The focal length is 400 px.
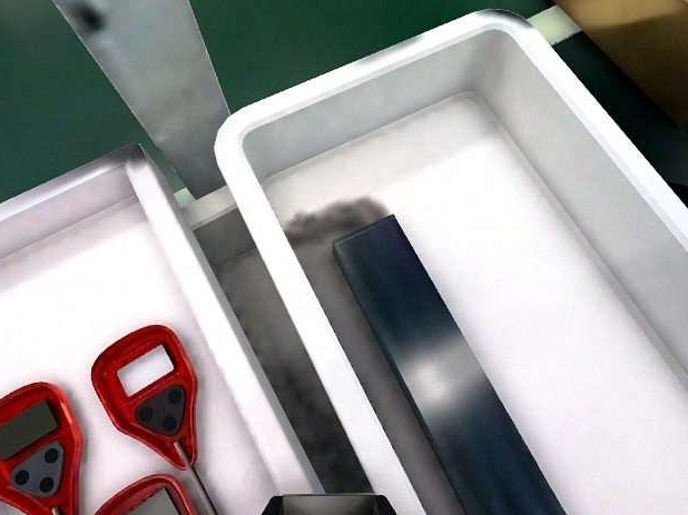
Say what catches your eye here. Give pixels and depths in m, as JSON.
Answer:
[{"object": "red thermometer shell", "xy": [137, 363], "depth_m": 0.192}]

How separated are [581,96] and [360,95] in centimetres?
10.4

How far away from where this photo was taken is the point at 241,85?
0.37 metres

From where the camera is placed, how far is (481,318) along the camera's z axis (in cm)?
20.8

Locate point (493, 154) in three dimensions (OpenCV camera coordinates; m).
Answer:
(0.086, -0.060, 0.240)

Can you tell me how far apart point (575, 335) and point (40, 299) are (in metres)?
0.28

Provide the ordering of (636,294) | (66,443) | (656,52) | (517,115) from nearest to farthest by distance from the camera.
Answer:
1. (66,443)
2. (636,294)
3. (517,115)
4. (656,52)

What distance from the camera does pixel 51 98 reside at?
0.36 metres

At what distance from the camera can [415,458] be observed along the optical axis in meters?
0.18

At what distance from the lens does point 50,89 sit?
1.196ft

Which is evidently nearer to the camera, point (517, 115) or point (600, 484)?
point (600, 484)

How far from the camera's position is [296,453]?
16.3 cm

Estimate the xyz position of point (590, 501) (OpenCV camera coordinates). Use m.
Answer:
(0.110, 0.110, 0.182)

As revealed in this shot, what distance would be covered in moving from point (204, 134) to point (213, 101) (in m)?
0.02

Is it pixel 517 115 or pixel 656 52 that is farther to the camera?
pixel 656 52

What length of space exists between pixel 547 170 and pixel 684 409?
5.27 inches

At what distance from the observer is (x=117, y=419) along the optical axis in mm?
179

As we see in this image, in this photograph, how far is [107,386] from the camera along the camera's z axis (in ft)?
0.61
